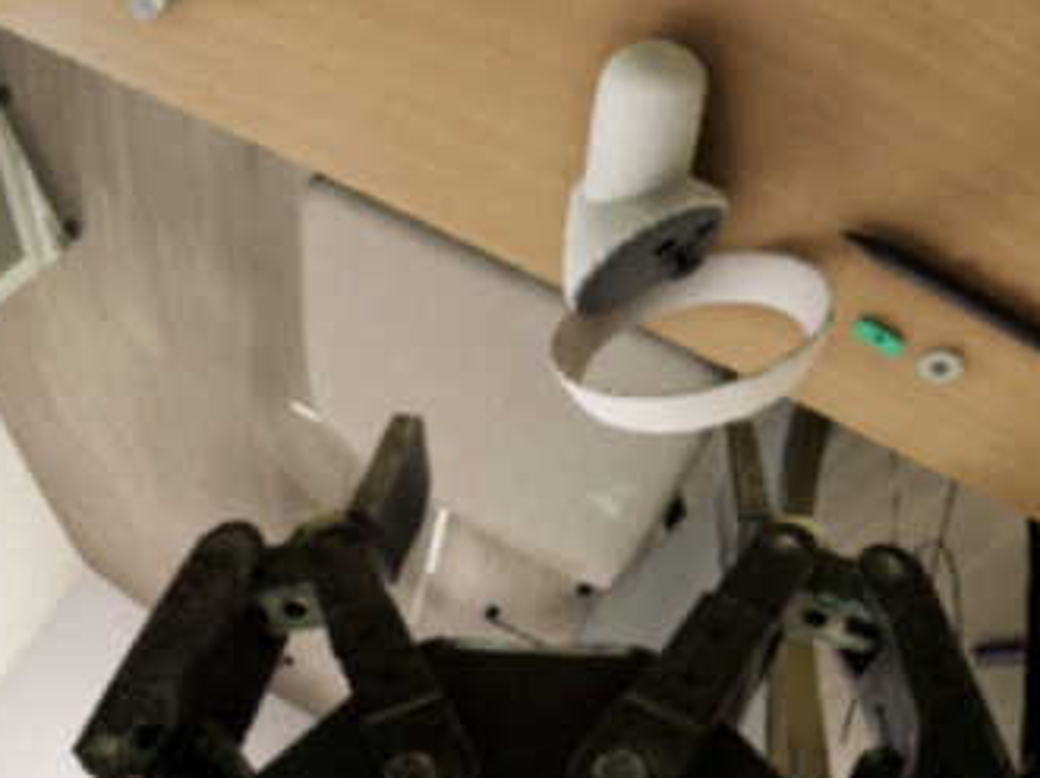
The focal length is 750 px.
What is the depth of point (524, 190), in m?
0.328
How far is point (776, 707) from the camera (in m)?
0.328
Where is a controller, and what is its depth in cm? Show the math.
Position in the image: (631, 181)
Opposite edges: (589, 153), (746, 415)
Span in the image = √((746 − 589)² + (415 − 153)²) = 305 px
Actual span ≈ 10.8 cm
Depth = focal length × actual span / span in the image = 750 × 10.8 / 305 = 26.6 cm
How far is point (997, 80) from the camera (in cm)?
22.8
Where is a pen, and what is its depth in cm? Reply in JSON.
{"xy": [1013, 322], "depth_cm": 27.5}
